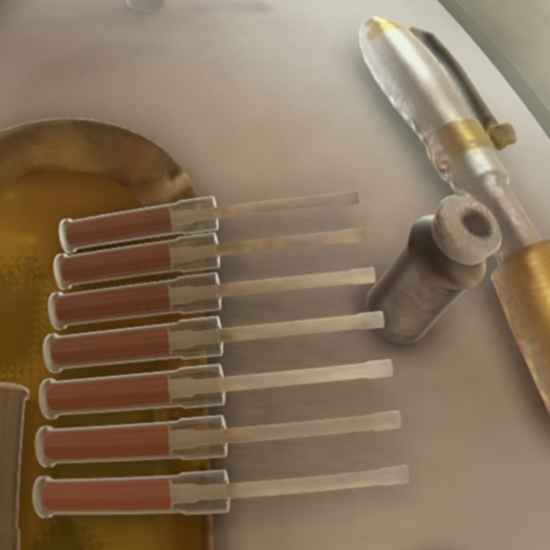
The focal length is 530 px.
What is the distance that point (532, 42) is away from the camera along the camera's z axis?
25.3 cm

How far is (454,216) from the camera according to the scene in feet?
0.388

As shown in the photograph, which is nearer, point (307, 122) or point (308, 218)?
point (308, 218)

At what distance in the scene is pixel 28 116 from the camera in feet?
0.565

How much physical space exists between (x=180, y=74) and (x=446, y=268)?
0.134 metres

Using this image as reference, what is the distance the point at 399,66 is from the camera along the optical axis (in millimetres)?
196

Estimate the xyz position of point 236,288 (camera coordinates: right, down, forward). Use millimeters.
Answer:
(-9, 3, 125)

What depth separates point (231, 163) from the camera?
0.579 ft

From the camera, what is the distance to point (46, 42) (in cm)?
19.8

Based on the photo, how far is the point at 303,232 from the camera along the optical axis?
16.7 centimetres

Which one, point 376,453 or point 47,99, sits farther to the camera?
point 47,99

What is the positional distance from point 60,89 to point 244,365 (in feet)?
0.424

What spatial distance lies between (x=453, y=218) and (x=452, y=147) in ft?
0.231

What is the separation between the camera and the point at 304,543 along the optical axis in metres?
0.116

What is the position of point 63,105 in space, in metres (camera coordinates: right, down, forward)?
(-0.077, -0.065, 0.178)

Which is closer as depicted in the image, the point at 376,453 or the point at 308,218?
the point at 376,453

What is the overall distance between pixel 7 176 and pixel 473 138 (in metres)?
0.158
